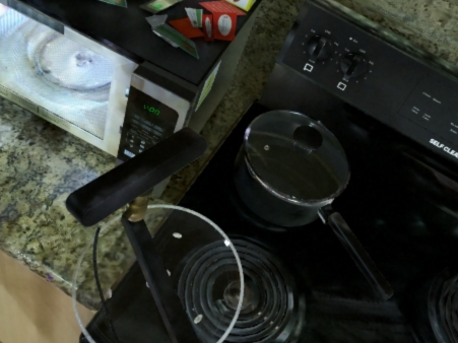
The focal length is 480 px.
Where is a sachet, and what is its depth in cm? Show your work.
Location: (176, 40)
Opposite edges: (157, 25), (196, 50)
Size in pixels = √((196 - 157)² + (50 - 25)²) = 46 px
Actual size ≈ 7.5 cm
Depth = focal length · actual size / size in pixels = 480 · 7.5 / 46 = 78.3 cm
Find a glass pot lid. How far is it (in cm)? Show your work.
Location: (291, 155)
Opposite edges: (247, 127), (346, 186)
Size in pixels = √((346 - 247)² + (186 - 127)²) = 115 px
Actual size ≈ 20.2 cm
Depth = focal length · actual size / size in pixels = 480 · 20.2 / 115 = 84.3 cm
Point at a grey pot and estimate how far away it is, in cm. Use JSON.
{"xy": [248, 184], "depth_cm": 83.6}
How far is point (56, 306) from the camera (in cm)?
92.8
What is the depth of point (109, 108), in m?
0.823
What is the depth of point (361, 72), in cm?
88.9
